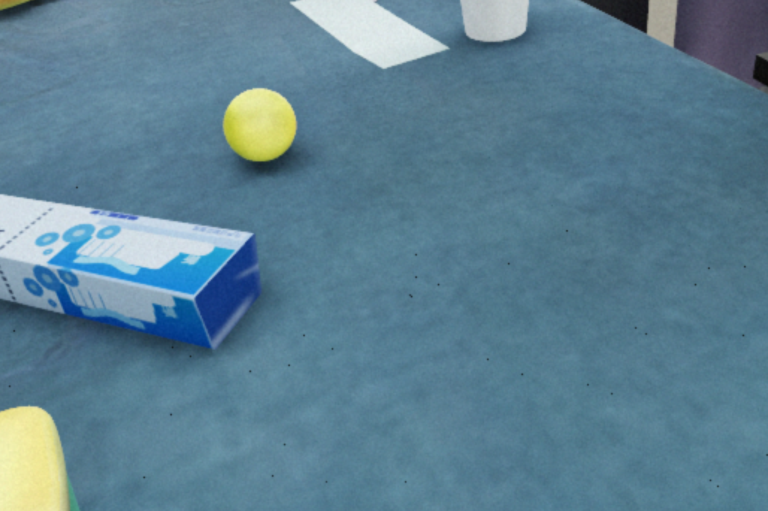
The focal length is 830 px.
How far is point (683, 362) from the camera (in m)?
0.380
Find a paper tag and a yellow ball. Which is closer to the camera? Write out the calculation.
Paper tag: pixel (387, 30), depth ≈ 77.3 cm
Yellow ball: pixel (259, 127), depth ≈ 55.8 cm
Compare the depths: 55.8 < 77.3
Closer to the camera: yellow ball
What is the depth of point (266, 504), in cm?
34.3
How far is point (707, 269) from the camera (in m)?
0.432
